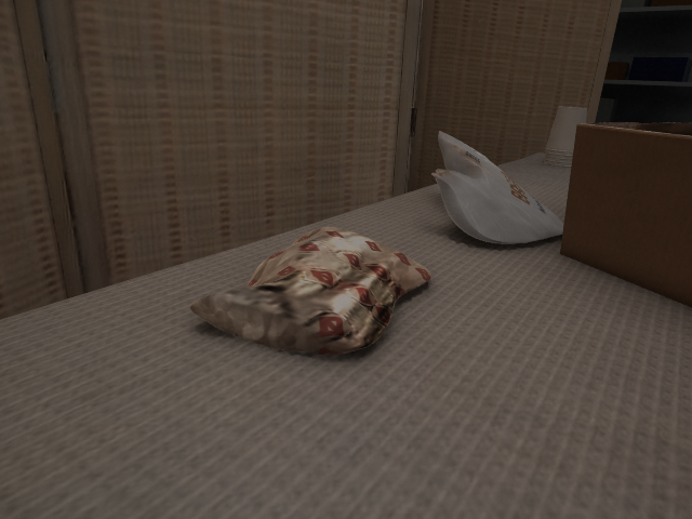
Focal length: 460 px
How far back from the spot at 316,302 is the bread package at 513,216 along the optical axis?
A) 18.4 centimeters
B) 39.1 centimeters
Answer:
A
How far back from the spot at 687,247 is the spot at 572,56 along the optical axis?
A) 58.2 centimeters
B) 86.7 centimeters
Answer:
B
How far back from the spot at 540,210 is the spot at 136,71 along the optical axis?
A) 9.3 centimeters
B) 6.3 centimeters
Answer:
A
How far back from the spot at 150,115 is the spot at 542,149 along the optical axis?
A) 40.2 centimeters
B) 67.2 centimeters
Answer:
B
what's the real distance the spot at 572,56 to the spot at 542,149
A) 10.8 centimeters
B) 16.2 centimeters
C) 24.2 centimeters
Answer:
C
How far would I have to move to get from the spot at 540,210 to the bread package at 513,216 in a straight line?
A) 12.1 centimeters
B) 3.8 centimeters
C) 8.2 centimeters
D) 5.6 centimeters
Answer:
D
